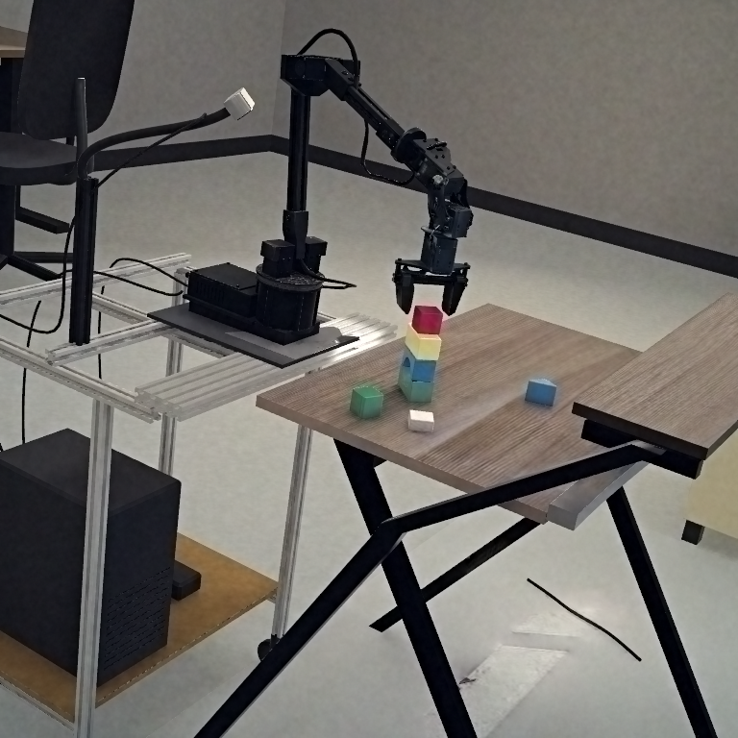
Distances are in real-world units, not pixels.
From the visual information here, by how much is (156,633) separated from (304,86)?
34.33 inches

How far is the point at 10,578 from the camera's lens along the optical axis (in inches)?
67.94

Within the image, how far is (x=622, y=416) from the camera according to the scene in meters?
1.153

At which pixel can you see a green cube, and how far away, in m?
(362,396), 1.377 m

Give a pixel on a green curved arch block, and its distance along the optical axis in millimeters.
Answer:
[405,381], 1489 millimeters

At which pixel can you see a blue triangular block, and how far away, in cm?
(541,388), 150.9 cm

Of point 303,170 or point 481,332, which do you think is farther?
point 481,332

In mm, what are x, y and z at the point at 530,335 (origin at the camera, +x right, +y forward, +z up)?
(259, 1790, 53)

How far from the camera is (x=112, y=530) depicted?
1591 mm

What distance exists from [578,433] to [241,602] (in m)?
0.779

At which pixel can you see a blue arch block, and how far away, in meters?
[427, 375], 1.447 meters

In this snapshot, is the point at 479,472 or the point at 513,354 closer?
the point at 479,472

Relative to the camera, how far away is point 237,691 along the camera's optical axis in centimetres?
152.5

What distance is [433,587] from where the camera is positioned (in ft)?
6.980

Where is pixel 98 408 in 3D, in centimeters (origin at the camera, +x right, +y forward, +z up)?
(-34.9, 144.4, -5.1)

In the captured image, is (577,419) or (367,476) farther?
(577,419)

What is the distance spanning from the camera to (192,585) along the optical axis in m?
1.937

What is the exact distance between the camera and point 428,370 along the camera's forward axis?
144.4 centimetres

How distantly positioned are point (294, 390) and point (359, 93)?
0.394 m

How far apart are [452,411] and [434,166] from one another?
1.029ft

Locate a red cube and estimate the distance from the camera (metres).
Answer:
[427, 318], 1.432 metres

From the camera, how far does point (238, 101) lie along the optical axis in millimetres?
1311

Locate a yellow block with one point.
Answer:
(427, 350)
